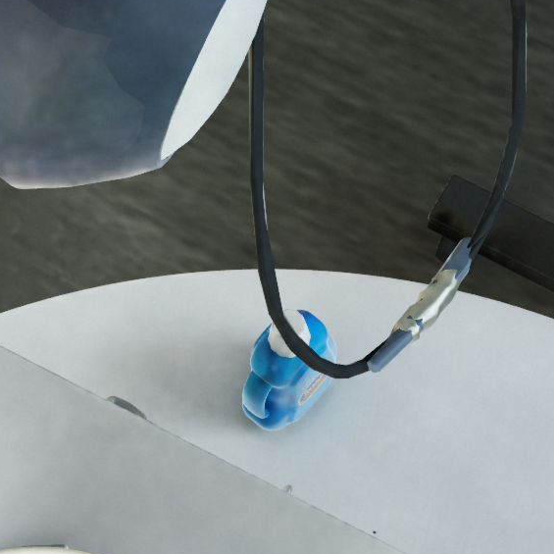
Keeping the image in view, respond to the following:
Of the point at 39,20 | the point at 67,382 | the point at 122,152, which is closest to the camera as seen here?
the point at 39,20

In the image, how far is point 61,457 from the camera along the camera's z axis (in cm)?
72.3

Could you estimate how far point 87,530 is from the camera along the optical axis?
0.71 metres

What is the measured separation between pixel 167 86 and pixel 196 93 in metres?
0.01

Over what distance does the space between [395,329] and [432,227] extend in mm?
1264

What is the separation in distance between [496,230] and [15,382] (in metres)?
1.23

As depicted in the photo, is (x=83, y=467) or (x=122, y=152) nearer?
(x=122, y=152)

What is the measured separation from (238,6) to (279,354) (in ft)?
2.18

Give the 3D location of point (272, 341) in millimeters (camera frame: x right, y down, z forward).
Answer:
(-3, 37, 1100)

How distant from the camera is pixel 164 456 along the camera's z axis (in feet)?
2.37

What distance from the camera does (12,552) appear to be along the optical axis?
0.62 metres

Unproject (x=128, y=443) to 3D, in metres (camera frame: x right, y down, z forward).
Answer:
(-0.056, 0.063, 0.724)

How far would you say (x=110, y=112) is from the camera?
1.439ft

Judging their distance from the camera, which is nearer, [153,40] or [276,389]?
[153,40]

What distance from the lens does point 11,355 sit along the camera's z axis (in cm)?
73.8

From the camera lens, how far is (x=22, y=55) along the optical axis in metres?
0.43

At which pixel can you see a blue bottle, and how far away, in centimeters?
(291,388), 112.6 centimeters

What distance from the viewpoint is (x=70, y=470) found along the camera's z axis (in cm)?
72.1
